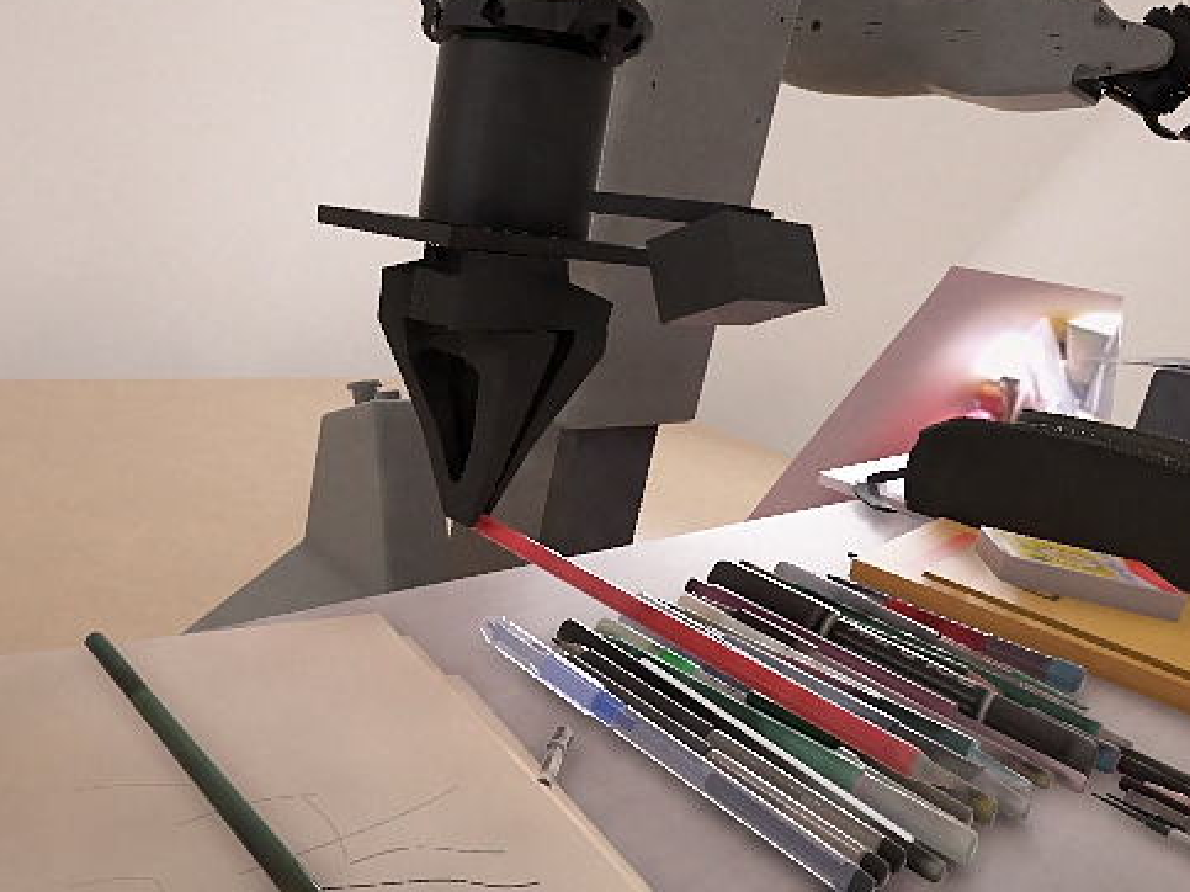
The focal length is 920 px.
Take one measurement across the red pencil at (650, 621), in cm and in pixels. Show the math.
Real size ≈ 15.5 cm
Edge pixels: (475, 527), (955, 785)
Apparent size = √((955 − 475)² + (785 − 527)²) = 545 px
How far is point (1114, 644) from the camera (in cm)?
37.7
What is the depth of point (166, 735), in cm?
22.4
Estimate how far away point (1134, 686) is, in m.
0.366
